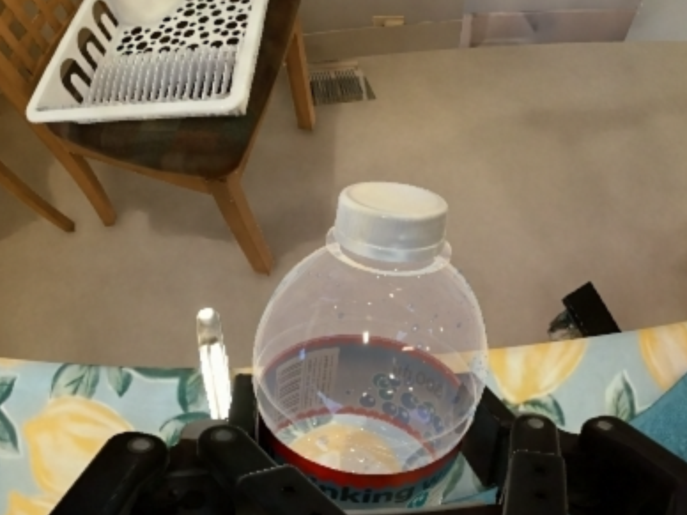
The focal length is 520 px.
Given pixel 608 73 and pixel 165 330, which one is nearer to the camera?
pixel 165 330

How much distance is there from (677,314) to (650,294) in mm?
87

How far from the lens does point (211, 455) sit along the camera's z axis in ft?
0.34

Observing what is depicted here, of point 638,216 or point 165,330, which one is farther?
point 638,216

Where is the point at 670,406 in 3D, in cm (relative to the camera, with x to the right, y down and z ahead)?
(21.3, 9.9, 28.4)

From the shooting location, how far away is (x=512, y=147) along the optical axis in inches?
49.94

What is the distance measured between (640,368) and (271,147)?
3.677ft

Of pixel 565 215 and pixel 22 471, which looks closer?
pixel 22 471

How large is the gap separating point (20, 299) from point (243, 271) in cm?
59.3

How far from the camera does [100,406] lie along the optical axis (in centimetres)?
29.8

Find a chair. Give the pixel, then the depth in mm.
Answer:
(174, 151), 733 mm

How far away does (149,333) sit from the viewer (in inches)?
43.29

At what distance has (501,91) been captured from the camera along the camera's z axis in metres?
1.34

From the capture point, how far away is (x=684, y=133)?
1.27 metres

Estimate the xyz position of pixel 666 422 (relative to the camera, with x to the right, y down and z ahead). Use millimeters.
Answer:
(208, 107, 278)

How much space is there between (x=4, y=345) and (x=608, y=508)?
1.33m

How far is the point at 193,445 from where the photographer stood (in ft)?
0.39

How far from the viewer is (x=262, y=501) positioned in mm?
85
